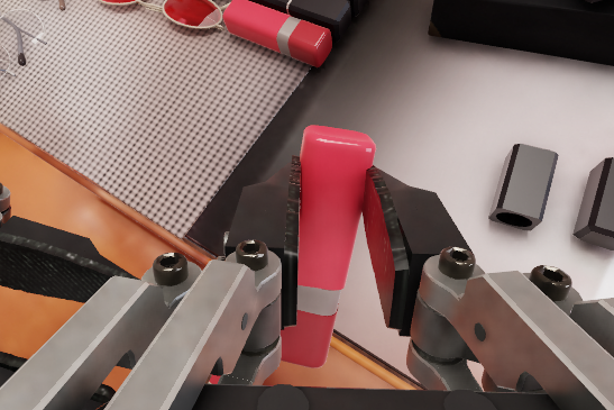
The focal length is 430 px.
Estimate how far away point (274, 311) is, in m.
0.074
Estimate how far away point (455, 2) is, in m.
0.243
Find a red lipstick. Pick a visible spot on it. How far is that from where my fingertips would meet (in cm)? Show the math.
Where the fingertips would meet: pixel (329, 171), depth ≈ 13.6 cm
Red lipstick: pixel (312, 39), depth ≈ 26.8 cm
Ahead = object depth − fingertip depth = 26.8 − 13.6 = 13.2 cm
Right of the fingertips ≈ 0.5 cm
Down from the fingertips ≈ -9.0 cm
Distance = √(ahead² + right² + down²) = √(13.2² + 0.5² + (-9.0)²) = 16.0 cm
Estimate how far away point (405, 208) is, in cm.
9.2
